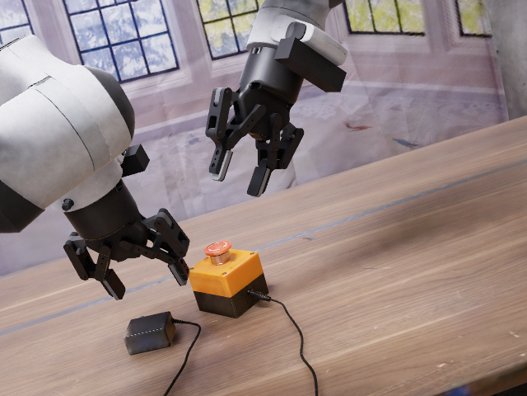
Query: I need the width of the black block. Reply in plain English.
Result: The true width of the black block is 7.0 cm.
